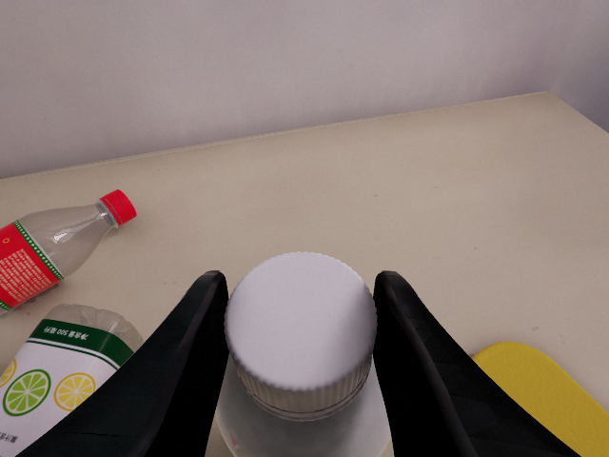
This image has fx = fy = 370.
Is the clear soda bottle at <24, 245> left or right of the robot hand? My answer: left.
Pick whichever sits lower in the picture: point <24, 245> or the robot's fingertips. In the picture, the robot's fingertips appear lower than point <24, 245>.
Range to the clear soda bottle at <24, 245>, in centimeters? The depth is 28.0 centimetres.
